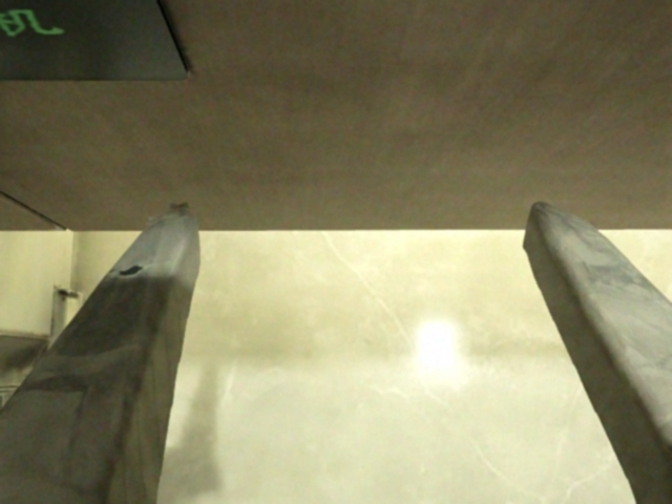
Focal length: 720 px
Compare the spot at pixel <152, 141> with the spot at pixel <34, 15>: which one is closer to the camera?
The spot at pixel <34, 15> is in front.
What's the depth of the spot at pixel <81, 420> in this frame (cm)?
I'd say 8 centimetres.
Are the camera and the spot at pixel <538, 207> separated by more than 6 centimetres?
yes
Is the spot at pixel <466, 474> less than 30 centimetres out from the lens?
no
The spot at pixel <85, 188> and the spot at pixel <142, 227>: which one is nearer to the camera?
It's the spot at pixel <85, 188>.
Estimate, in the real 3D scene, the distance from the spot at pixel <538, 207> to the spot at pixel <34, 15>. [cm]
roughly 11 centimetres
